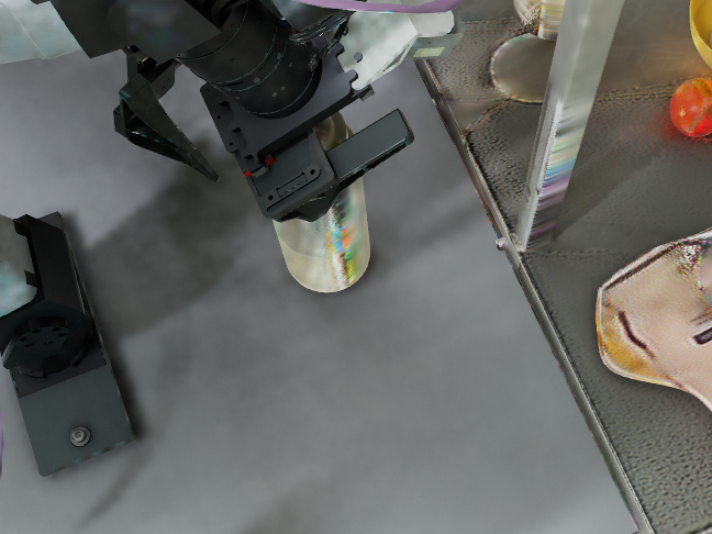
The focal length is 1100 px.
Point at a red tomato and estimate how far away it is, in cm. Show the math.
Location: (699, 113)
Edge pixels: (698, 78), (698, 136)
Apparent size = 136 - 78 = 58 px
Physical size ~ 5.0 cm
Depth = focal length * physical size / apparent size = 1100 * 5.0 / 58 = 94.8 cm
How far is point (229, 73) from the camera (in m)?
0.576
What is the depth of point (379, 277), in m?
0.923
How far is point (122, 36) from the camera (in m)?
0.511
